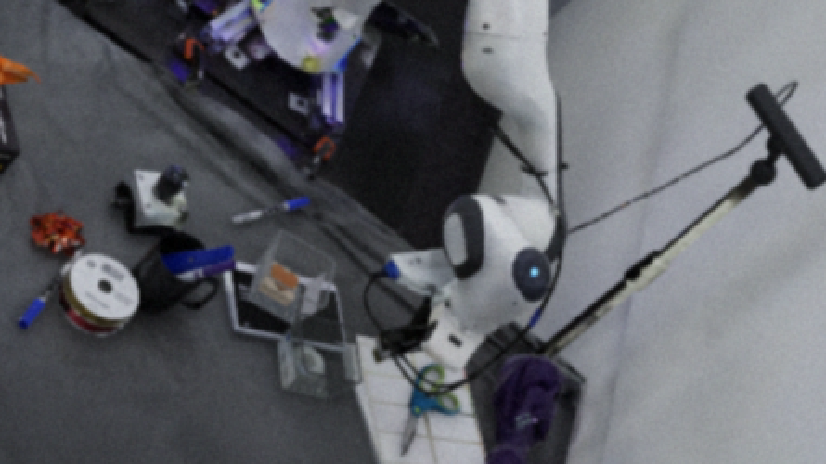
Estimate the clear container near x=309, y=331's real width, not how big it looks in the image.
0.4 feet, roughly.
what depth is the black cup near x=158, y=301 at
Looks like 7.3 feet.
open gripper how much for the white disc near x=125, y=301?
I'd estimate 0.3 feet.
